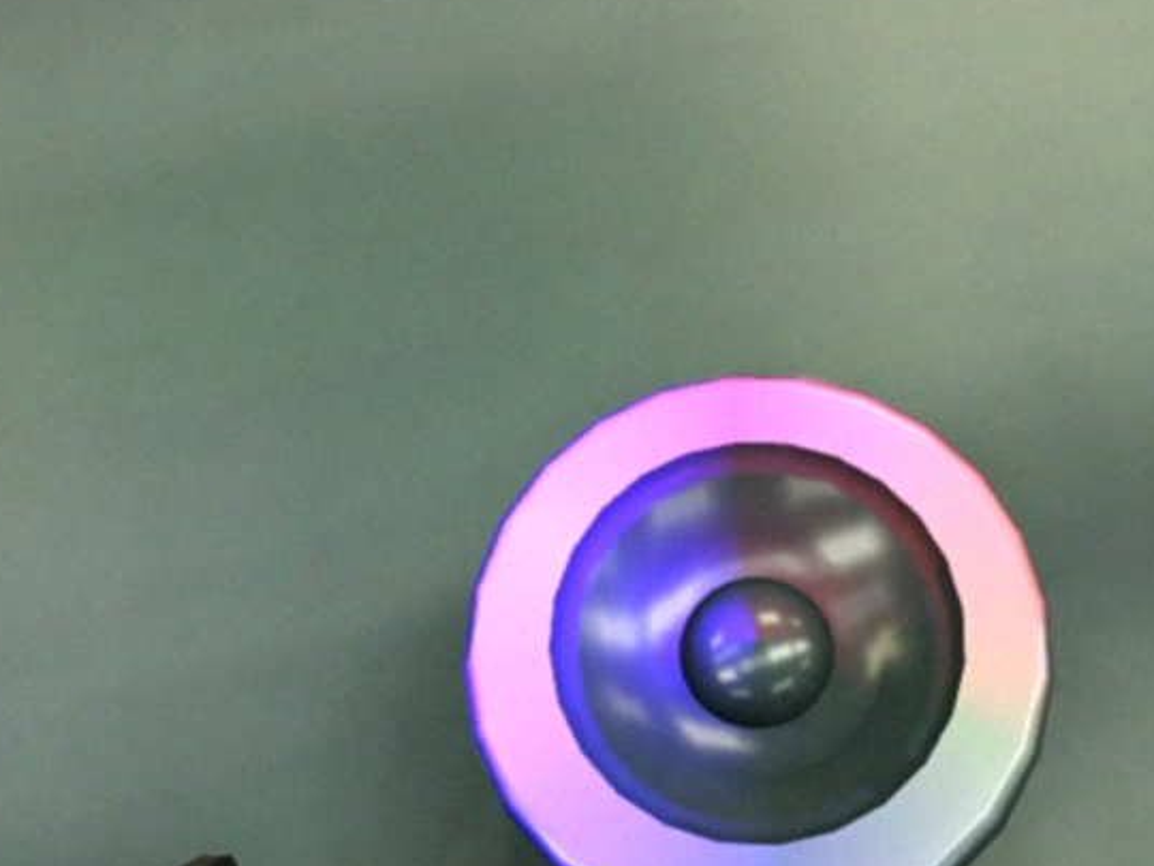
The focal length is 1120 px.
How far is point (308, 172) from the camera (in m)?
0.211
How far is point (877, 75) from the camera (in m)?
0.214
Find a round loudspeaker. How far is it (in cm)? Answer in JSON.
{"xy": [868, 670], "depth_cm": 11.3}
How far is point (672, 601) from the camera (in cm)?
11.7
